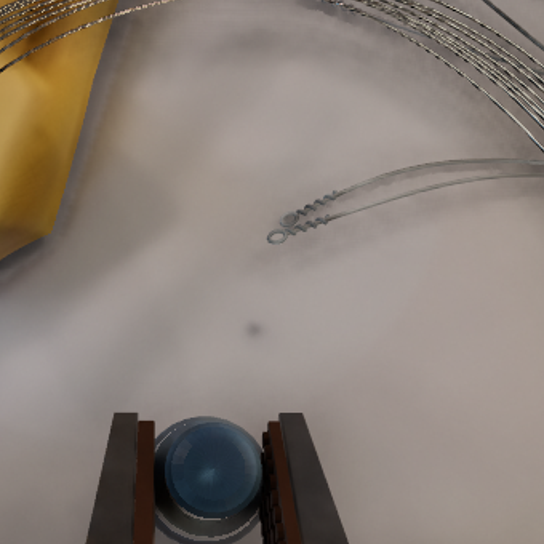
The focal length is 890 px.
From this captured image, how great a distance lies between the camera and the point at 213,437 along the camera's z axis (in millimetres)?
145

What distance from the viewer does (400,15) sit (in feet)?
0.70

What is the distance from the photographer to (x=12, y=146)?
196 millimetres

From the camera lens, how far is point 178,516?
0.16 metres

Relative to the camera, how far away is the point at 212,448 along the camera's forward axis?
0.474 feet

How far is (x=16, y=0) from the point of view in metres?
0.20

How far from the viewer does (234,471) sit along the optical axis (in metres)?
0.14

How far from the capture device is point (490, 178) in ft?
0.70

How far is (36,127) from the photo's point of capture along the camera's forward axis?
19.9cm

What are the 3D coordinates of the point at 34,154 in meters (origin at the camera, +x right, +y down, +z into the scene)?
(-0.054, -0.026, 0.199)
